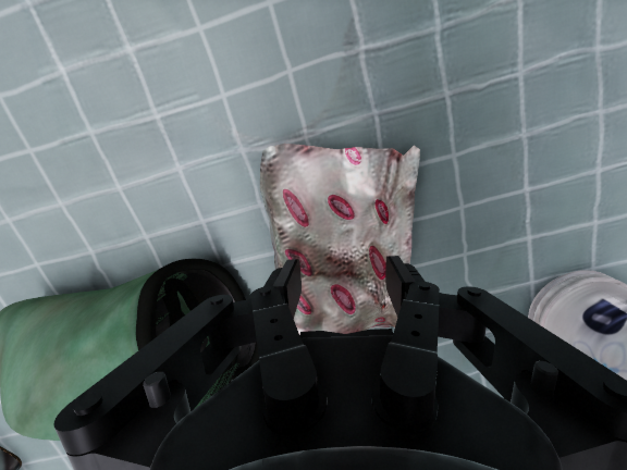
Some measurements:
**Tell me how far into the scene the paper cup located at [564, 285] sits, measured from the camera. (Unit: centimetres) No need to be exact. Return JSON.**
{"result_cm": 18}

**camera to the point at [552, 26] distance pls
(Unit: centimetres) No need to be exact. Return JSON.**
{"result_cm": 15}

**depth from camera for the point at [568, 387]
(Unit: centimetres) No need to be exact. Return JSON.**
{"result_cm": 6}

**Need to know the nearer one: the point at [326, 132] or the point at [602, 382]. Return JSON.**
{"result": "point at [602, 382]"}

